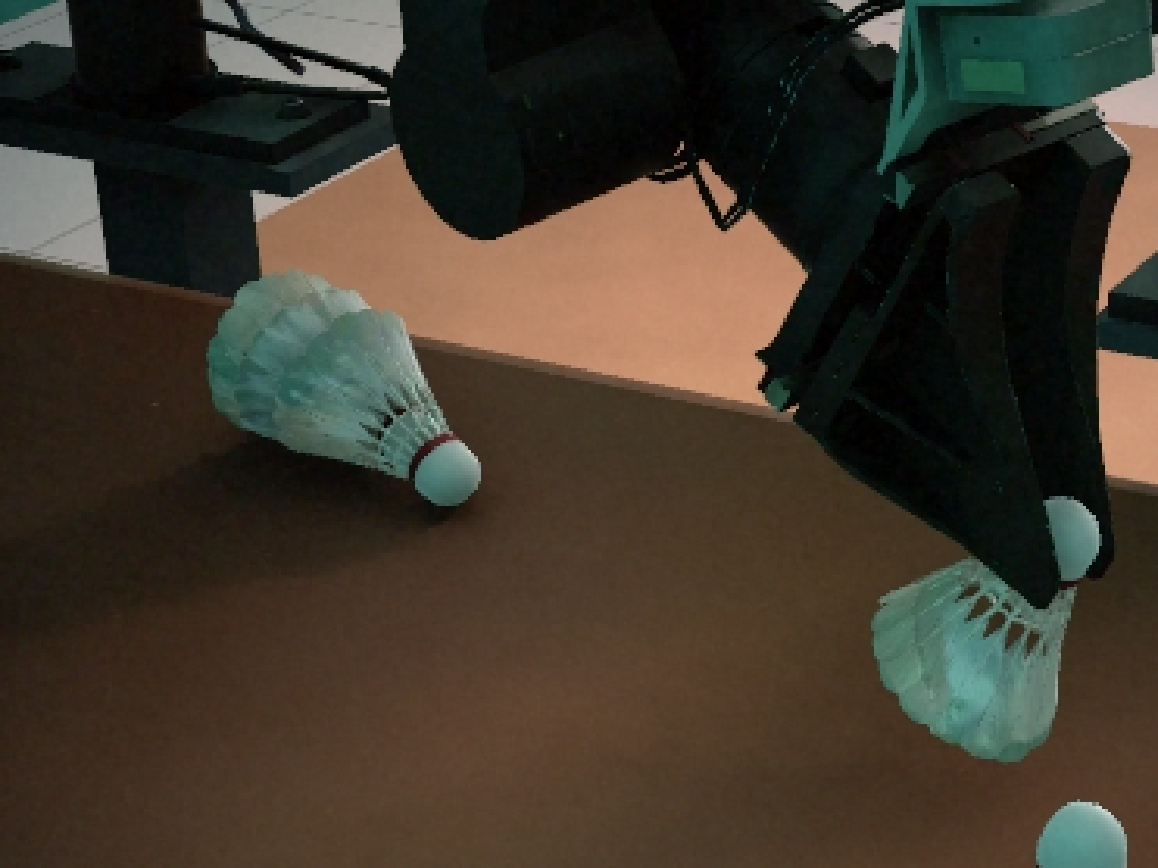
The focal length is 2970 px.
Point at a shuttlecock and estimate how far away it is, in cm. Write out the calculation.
Location: (934, 638)
Opposite edges: (893, 593), (1063, 638)
Apparent size = sqrt((1063 - 893)^2 + (638 - 593)^2) = 176 px
Actual size ≈ 5.3 cm
Depth = focal length * actual size / apparent size = 2970 * 5.3 / 176 = 89.4 cm
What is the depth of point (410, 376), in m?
1.078
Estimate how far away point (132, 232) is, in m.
1.437
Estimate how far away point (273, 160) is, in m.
1.350
